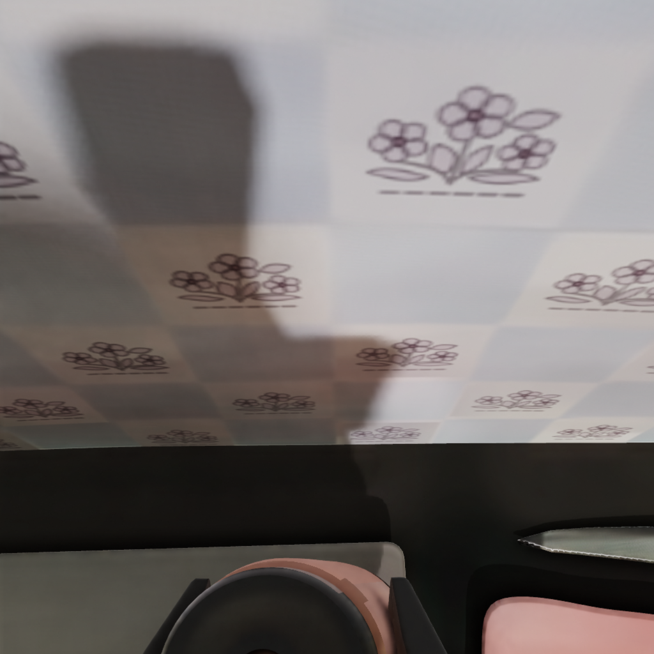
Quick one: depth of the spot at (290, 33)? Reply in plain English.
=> The camera depth at the spot at (290, 33) is 7.8 cm.
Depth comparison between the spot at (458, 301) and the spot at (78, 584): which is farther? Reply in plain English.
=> Depth comparison of the spot at (458, 301) and the spot at (78, 584): the farther is the spot at (78, 584).
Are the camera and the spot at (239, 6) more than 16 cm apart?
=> No
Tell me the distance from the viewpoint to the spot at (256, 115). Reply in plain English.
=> The spot at (256, 115) sits 9.1 cm from the camera.
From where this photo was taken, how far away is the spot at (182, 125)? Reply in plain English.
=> The camera's distance to the spot at (182, 125) comes out to 9.2 cm.
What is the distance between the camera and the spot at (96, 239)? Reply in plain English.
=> The spot at (96, 239) lies at roughly 12.0 cm from the camera.
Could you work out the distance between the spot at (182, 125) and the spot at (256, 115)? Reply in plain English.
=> From the spot at (182, 125) to the spot at (256, 115) it is 1.2 cm.
